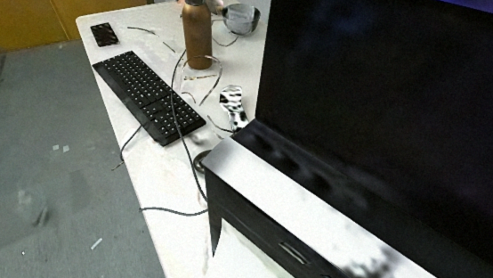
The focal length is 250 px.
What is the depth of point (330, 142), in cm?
10.9
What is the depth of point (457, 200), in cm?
8.7
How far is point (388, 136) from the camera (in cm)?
9.0
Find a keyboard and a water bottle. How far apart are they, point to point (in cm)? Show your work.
Keyboard: at (125, 67), depth ≈ 81.9 cm
Water bottle: at (195, 42), depth ≈ 77.9 cm
Gap across the image ≈ 24.5 cm
Depth gap = 81.9 - 77.9 = 4.0 cm
Total distance = √(gap across the image² + depth gap²) = √(24.5² + 4.0²) = 24.8 cm
